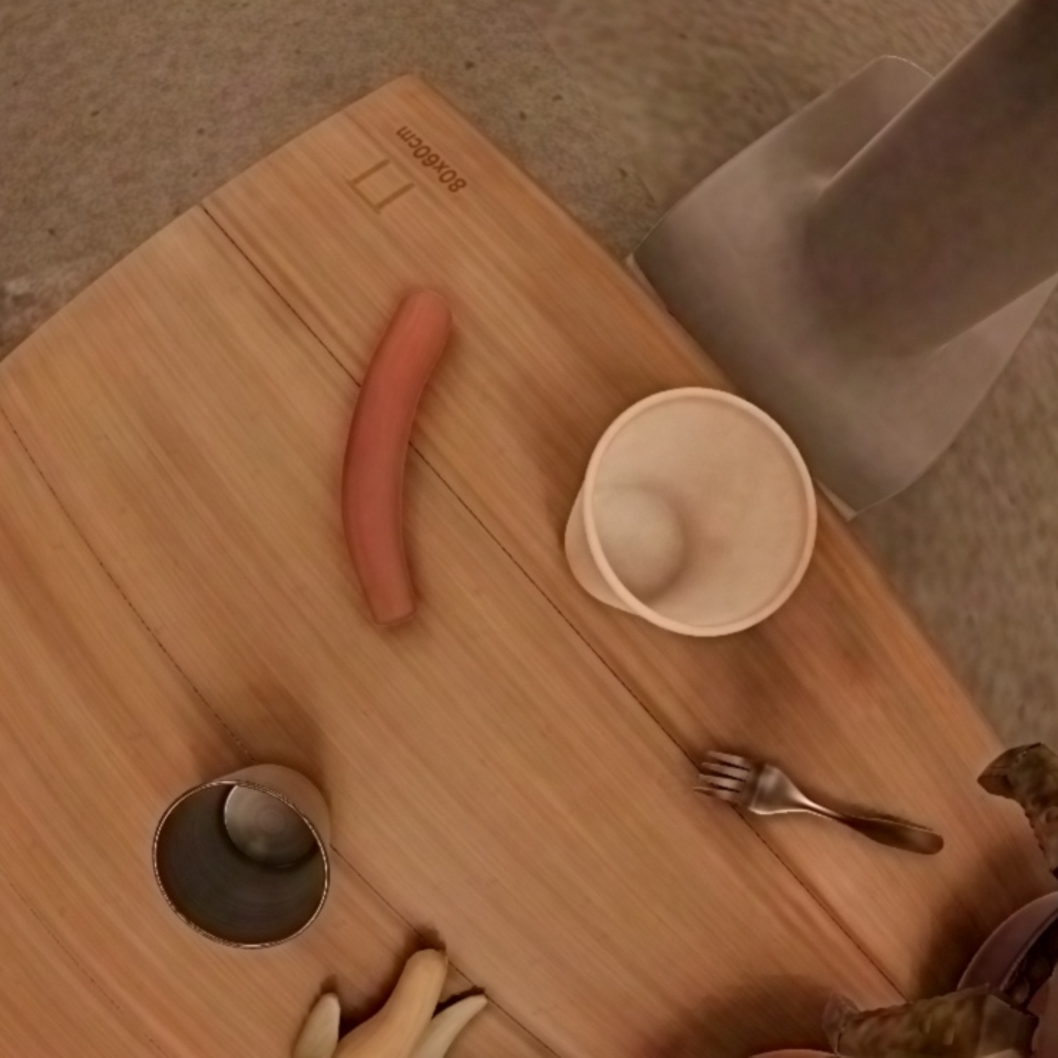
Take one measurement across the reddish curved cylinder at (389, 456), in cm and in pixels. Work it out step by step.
True size ≈ 14.4 cm
Edges: (370, 613), (409, 292)
Size in the image = √((409 - 370)² + (613 - 292)²) = 323 px
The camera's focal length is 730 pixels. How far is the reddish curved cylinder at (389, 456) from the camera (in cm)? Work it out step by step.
Depth = focal length × true size / size in the image = 730 × 14.4 / 323 = 32.5 cm
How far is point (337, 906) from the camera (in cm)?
29.8
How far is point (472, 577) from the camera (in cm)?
33.0
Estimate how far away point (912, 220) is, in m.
0.42
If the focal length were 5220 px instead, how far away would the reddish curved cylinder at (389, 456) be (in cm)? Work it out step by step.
Depth = focal length × true size / size in the image = 5220 × 14.4 / 323 = 232.7 cm
